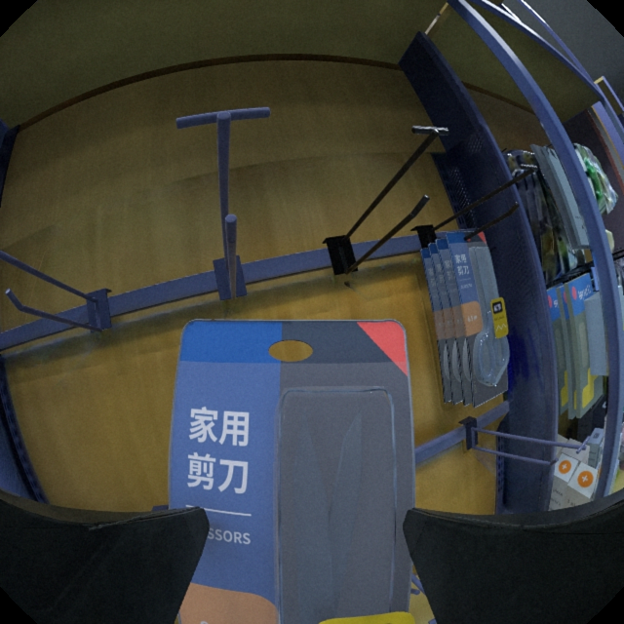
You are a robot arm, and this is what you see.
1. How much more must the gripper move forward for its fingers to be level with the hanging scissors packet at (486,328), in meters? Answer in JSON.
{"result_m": 0.267}
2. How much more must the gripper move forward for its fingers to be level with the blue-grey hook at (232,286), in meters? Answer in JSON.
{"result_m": 0.202}
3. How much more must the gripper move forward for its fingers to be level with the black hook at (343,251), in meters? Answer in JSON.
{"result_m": 0.331}
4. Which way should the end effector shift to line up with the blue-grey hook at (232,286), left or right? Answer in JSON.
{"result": "left"}
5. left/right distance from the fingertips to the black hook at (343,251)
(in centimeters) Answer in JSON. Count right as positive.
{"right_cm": 4.7}
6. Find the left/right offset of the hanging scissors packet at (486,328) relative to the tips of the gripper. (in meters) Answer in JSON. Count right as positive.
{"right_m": 0.241}
